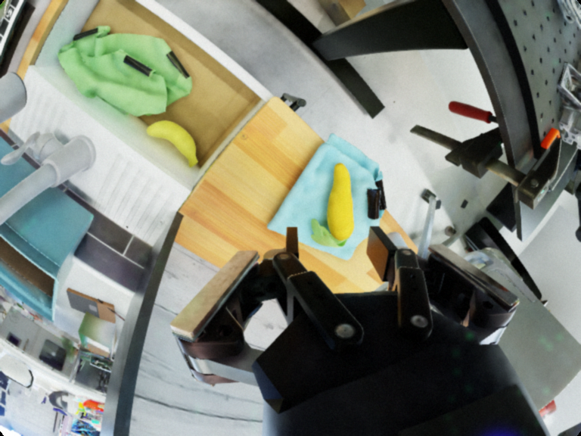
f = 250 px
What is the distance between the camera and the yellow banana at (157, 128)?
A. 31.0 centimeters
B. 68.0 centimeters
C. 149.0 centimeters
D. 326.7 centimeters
A
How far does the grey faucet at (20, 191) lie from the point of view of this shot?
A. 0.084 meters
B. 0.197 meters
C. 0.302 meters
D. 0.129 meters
D
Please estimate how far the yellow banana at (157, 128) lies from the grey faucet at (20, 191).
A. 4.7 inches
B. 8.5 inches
B
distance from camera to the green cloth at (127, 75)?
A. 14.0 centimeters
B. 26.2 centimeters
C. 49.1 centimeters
B
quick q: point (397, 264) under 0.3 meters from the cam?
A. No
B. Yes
B
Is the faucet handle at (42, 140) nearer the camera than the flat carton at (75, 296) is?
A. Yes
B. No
A
